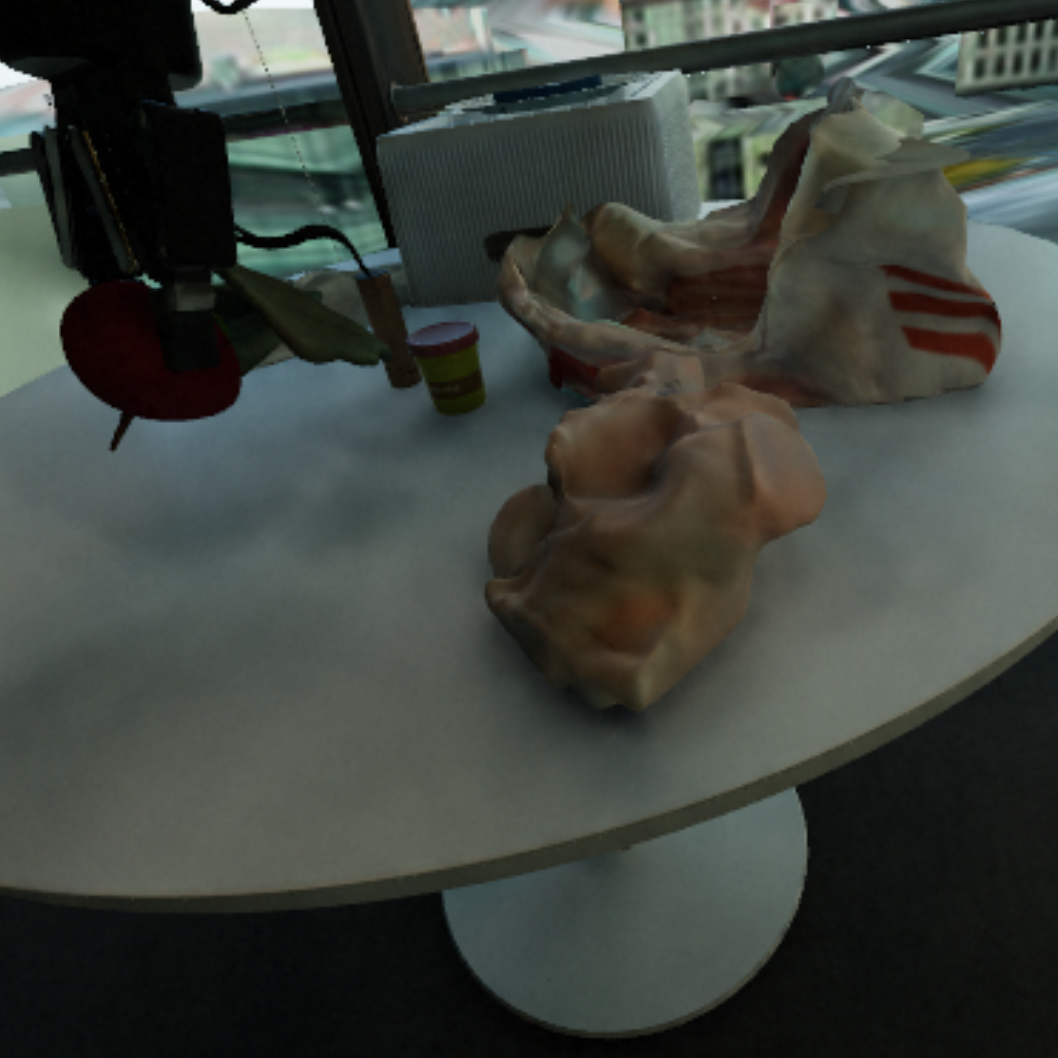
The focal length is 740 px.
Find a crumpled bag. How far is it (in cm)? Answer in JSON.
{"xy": [617, 577], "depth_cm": 27.3}
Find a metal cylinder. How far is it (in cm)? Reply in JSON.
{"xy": [383, 300], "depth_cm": 55.3}
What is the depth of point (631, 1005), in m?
0.873
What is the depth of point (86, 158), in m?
0.301
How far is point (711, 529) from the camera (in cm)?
27.1
